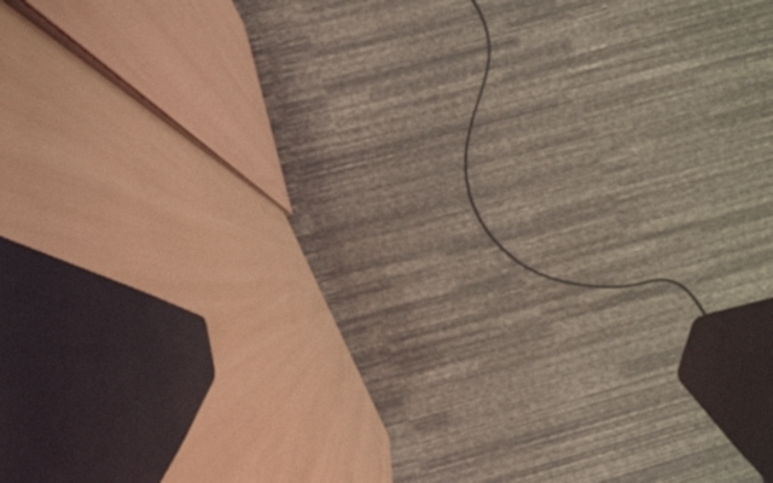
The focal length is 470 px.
the surface at (x=144, y=278) left-right offset relative to the gripper (cm; positive means right): -12.5
the surface at (x=145, y=254) L-R distance from jaws (cm; count right as positive): -13.1
end effector tip to the surface at (x=240, y=216) distance (cm): 44.9
depth of the surface at (x=145, y=254) (cm): 23.7
axial distance tip to the surface at (x=144, y=278) (cm): 13.6
